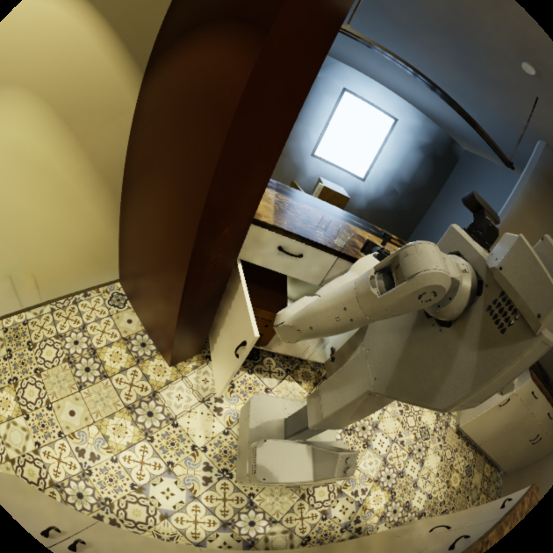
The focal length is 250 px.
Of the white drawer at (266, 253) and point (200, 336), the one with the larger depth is point (200, 336).
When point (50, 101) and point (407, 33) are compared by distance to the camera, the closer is point (50, 101).
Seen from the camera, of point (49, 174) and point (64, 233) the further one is point (64, 233).
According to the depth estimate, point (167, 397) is 121.2 centimetres from the camera.
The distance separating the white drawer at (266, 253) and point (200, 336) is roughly 62.5 centimetres.
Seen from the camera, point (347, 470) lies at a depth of 66.2 centimetres.
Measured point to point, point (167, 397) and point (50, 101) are 161.5 centimetres apart.
